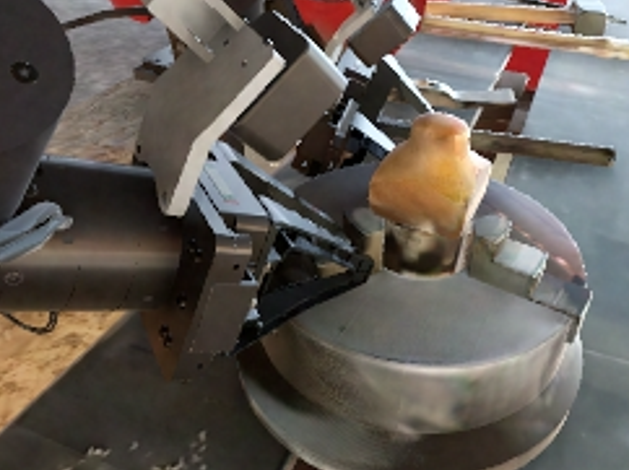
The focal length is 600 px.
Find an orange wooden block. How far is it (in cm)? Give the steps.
Pixel: (432, 188)
Endpoints: (408, 225), (461, 119)
Size in the image = sqrt((461 - 408)^2 + (225 - 119)^2) = 119 px
True size ≈ 5.7 cm
Distance from the camera = focal length * true size / size in the image = 600 * 5.7 / 119 = 28.7 cm
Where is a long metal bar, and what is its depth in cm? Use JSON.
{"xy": [604, 157], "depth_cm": 58.7}
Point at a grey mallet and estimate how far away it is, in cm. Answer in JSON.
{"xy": [591, 11], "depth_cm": 92.2}
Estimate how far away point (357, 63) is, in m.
0.454
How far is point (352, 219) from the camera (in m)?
0.299
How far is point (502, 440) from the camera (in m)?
0.296
